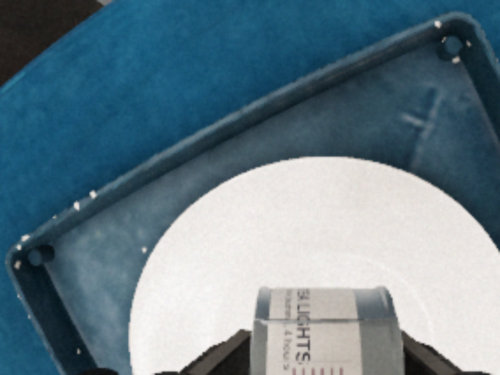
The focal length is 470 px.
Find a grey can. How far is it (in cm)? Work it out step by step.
Pixel: (351, 303)
Endpoints: (255, 302), (394, 302)
Size in the image = 394 - 255 = 139 px
Real size ~ 3.7 cm
Distance = focal length * real size / size in the image = 470 * 3.7 / 139 = 12.5 cm
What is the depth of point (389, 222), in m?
0.227
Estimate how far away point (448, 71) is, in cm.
22.8
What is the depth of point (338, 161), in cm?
21.6
